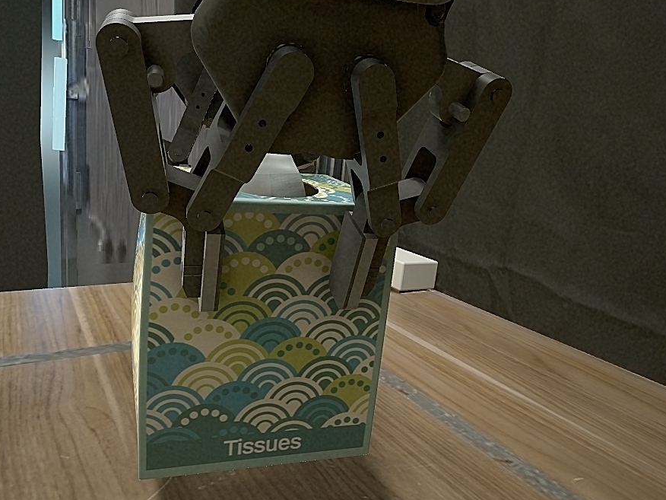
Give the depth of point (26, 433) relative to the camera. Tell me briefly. Somewhere near 36.6 cm.
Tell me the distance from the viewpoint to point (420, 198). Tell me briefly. Roughly 19.9 cm.
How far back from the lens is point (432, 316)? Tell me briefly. Roughly 70.4 cm.
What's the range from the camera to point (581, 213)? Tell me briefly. Point (581, 213) sits about 61.6 cm away.
